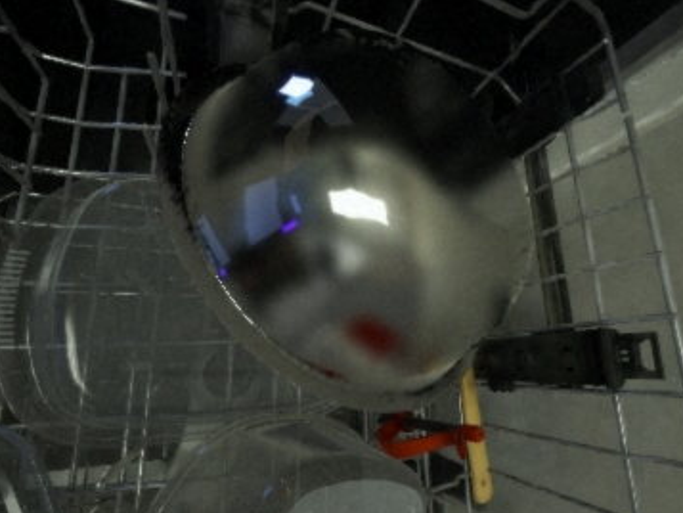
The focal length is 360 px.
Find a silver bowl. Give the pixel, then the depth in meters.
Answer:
[393,299], 0.166 meters

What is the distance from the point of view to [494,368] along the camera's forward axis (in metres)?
0.32

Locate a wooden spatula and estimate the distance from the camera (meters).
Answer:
[479, 460], 0.318 meters

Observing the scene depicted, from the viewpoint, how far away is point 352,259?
16.1 cm

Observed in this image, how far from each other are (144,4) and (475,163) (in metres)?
0.27

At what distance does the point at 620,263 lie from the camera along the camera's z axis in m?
0.23

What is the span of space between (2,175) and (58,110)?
0.14 metres

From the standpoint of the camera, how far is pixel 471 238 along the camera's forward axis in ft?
0.55

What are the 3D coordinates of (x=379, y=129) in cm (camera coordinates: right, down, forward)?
(1.9, -5.7, 16.3)

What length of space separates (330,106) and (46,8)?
726mm

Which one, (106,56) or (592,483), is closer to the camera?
(592,483)

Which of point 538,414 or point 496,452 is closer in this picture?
point 538,414

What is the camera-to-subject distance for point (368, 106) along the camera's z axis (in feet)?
0.55

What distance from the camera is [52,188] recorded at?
0.59 metres

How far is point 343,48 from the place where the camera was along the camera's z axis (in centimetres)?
18.6

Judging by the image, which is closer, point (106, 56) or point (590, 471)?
point (590, 471)

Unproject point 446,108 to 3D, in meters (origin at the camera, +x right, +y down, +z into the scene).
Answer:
(0.067, -0.090, 0.217)

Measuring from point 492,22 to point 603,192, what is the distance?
271 mm

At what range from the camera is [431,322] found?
175 millimetres
